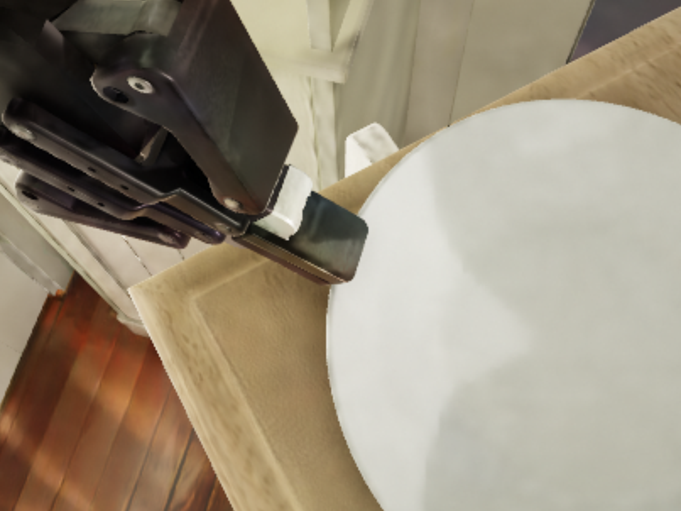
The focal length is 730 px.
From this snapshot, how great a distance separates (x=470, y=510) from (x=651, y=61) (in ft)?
0.635

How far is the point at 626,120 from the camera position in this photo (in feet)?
0.854

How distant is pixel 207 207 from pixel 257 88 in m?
0.039

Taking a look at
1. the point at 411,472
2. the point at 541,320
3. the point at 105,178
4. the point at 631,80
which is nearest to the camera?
the point at 105,178

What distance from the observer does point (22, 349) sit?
1182 mm

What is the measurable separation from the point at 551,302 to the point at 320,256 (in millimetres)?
83

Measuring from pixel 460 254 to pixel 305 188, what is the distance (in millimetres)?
69

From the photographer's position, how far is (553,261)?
25.3cm

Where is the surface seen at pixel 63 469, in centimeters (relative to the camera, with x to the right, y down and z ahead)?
(-43.6, 33.6, 112.1)

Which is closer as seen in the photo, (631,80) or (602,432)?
(602,432)

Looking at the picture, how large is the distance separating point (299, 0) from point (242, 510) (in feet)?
0.909

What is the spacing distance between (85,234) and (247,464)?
0.638 meters

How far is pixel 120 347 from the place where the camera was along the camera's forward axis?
119.6 cm

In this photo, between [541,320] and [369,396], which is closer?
[369,396]

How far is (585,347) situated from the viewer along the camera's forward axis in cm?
24.3

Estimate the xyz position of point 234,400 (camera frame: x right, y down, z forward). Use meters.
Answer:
(-0.037, 0.050, 0.249)

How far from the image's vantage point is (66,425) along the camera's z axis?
114.8cm

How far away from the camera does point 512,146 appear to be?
257 millimetres

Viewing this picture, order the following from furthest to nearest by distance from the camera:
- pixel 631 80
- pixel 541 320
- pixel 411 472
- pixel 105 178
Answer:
pixel 631 80, pixel 541 320, pixel 411 472, pixel 105 178

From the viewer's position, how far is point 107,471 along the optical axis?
1.118 m

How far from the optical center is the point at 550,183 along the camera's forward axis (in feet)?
0.850

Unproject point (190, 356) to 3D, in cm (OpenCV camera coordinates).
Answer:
(-5.3, 3.6, 25.6)
